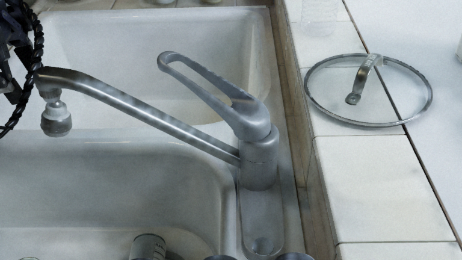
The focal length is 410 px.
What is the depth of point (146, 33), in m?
1.013
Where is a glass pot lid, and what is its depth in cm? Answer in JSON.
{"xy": [344, 80], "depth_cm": 56.0}
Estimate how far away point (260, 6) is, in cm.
99.6
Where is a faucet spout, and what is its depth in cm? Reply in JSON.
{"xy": [47, 88], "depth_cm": 44.9}
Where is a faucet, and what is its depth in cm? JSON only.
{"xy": [254, 112], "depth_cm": 48.4}
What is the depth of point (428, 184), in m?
0.444
